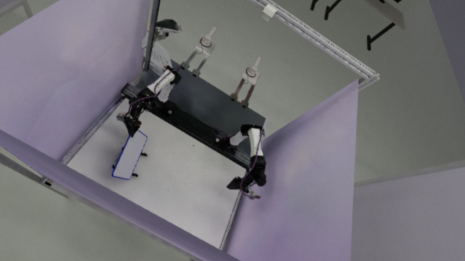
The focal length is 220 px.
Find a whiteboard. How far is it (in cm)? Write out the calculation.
Position in the image: (120, 168)
Endpoints: (120, 178), (140, 131)
Apparent size = sqrt((140 - 120)**2 + (178 - 131)**2) = 51 px
Physical size ~ 30.0 cm
Distance = focal length * physical size / apparent size = 220 * 30.0 / 51 = 129.4 cm
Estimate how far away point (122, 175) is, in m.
1.283
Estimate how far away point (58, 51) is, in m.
0.813
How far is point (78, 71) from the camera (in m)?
1.006
